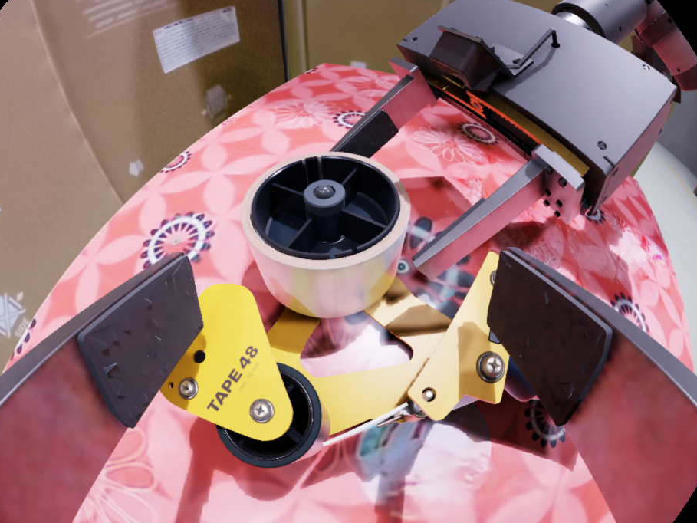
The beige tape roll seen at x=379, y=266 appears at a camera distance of 13 cm.
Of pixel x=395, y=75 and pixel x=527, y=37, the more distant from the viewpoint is pixel x=395, y=75.
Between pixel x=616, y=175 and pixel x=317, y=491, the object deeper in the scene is pixel x=317, y=491.
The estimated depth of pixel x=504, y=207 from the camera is 11 cm.
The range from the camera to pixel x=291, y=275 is 12 cm.
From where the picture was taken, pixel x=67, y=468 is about 2 cm away.
